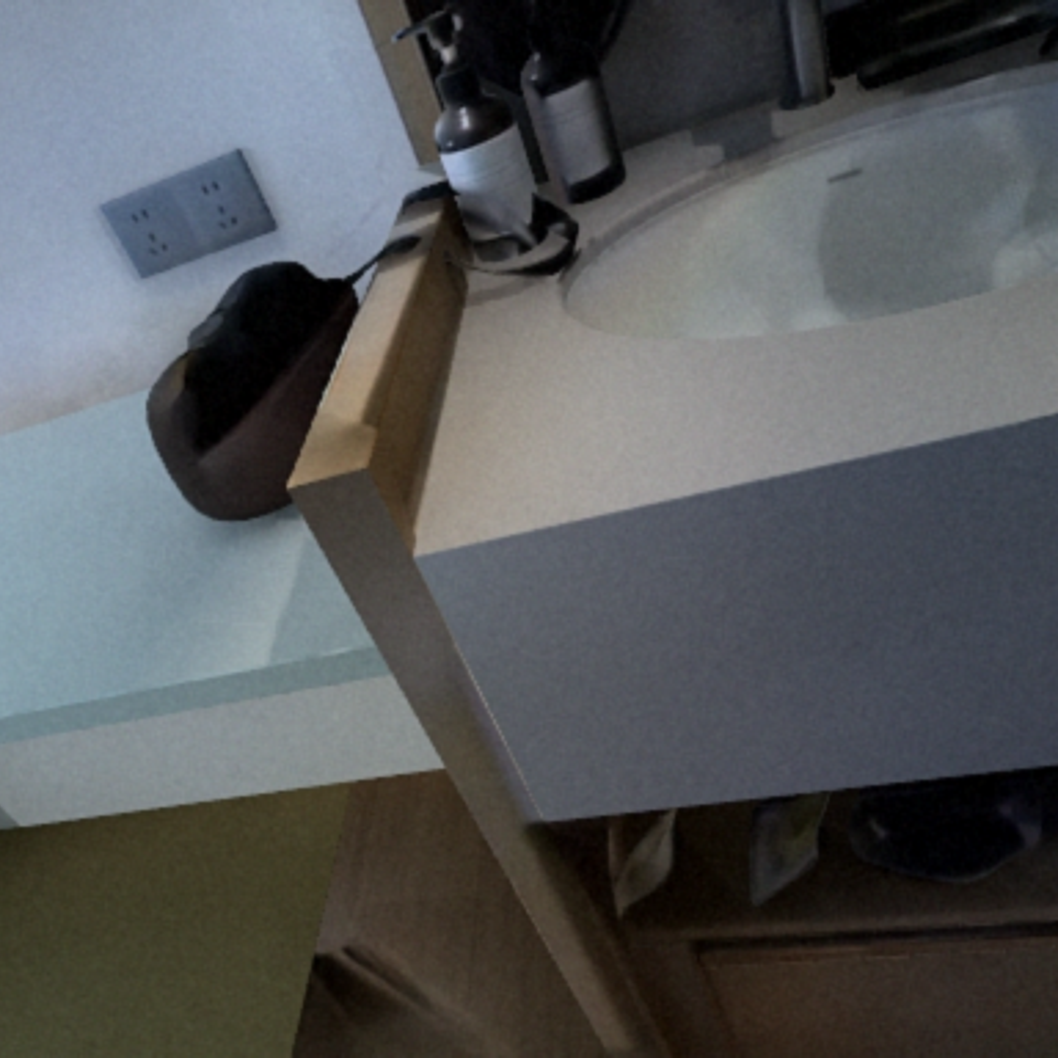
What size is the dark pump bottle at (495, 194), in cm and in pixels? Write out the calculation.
True span ≈ 11.4 cm
Edge pixels: (466, 105), (516, 255)
Apparent span = √((516 − 466)² + (255 − 105)²) = 158 px
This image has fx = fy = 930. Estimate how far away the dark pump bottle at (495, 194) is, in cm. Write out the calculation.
Distance = focal length × true span / apparent span = 930 × 11.4 / 158 = 67.1 cm
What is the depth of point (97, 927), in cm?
150.0
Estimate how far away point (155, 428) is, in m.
0.726
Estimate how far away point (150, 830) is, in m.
1.626
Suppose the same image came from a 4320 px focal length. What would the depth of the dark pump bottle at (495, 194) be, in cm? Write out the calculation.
Distance = focal length × true span / apparent span = 4320 × 11.4 / 158 = 311.7 cm
